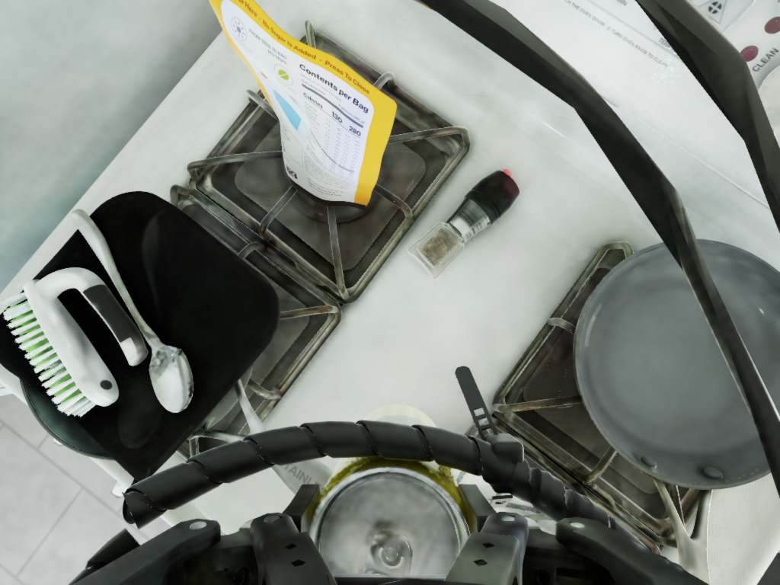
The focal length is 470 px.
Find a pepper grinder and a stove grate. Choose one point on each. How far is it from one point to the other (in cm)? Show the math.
Pepper grinder: pixel (484, 193), depth: about 44.6 cm
Stove grate: pixel (264, 240), depth: about 48.4 cm
Difference in the image plane: about 22.3 cm
Depth difference = 48.4 - 44.6 = 3.8 cm
Distance = sqrt(difference in the image plane^2 + depth difference^2) = sqrt(22.3^2 + 3.8^2) = 22.6 cm
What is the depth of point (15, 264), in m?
0.513
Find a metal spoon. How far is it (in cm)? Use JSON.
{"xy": [173, 394], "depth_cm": 34.7}
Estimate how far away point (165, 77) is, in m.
0.524
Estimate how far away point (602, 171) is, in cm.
47.9
